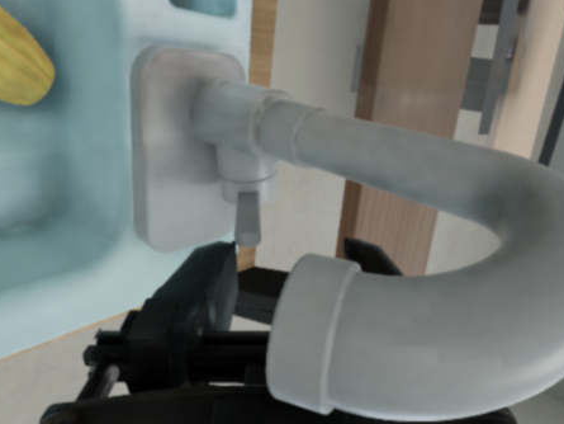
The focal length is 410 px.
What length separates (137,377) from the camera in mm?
100

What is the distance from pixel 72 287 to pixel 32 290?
14 mm

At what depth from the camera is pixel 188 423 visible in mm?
91

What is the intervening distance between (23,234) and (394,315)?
0.659 ft

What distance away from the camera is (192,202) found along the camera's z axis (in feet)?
0.615

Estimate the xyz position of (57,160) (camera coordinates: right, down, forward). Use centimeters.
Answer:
(-10.9, -2.5, 20.3)

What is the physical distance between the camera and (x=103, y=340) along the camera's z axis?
11.5cm

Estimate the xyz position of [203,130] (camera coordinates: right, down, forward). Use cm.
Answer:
(-3.2, -3.4, 16.9)

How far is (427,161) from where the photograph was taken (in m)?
0.106

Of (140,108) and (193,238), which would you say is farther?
(193,238)

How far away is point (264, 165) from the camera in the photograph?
16.8 centimetres

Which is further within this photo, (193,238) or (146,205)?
(193,238)

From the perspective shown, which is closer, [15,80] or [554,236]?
[554,236]

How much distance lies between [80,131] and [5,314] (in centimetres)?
8.3

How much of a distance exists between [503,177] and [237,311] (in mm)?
307

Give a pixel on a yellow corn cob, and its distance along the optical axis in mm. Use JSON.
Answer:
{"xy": [13, 70], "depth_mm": 155}

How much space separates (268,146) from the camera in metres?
0.148

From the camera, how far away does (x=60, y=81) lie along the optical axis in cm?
18.9
